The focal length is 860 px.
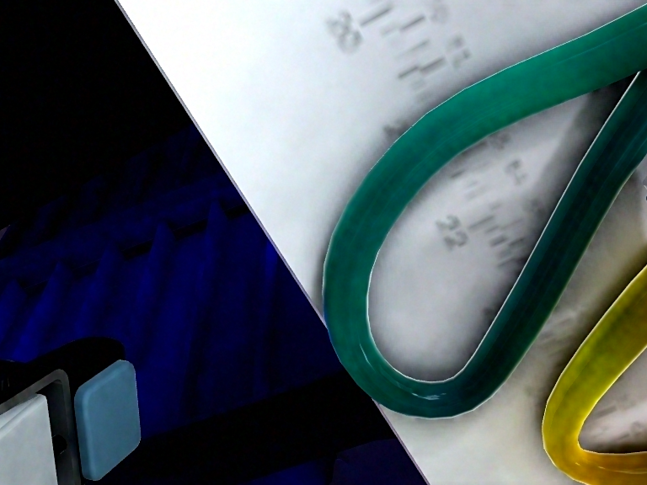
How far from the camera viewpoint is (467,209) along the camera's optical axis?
0.618 ft

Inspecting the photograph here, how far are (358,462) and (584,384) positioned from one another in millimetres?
383

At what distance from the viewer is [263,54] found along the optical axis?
6.72 inches

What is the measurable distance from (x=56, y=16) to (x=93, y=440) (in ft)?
1.329

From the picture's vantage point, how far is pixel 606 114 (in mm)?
179

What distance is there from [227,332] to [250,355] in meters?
0.040

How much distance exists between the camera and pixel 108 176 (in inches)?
33.08

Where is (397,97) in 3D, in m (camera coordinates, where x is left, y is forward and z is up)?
(-0.015, 0.176, 0.030)

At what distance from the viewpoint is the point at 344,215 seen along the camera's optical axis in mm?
181

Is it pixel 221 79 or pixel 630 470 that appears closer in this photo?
pixel 221 79

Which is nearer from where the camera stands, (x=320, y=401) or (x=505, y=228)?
(x=505, y=228)

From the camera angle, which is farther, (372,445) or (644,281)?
(372,445)

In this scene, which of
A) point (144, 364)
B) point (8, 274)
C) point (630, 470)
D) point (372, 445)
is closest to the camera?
point (630, 470)

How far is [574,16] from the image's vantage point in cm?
17.0

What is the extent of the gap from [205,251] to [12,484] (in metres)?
0.432

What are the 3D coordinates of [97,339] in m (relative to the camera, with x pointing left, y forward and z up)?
(0.052, 0.195, -0.022)

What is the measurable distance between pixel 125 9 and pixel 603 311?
12.6 cm

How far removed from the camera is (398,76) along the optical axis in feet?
0.571

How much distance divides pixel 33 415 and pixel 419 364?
3.56 inches

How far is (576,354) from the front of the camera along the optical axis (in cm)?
20.3

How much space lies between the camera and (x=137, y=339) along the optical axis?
533mm

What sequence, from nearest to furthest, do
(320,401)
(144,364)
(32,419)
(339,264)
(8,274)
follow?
1. (32,419)
2. (339,264)
3. (320,401)
4. (144,364)
5. (8,274)

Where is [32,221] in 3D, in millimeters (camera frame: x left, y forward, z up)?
(289, 847, 21)
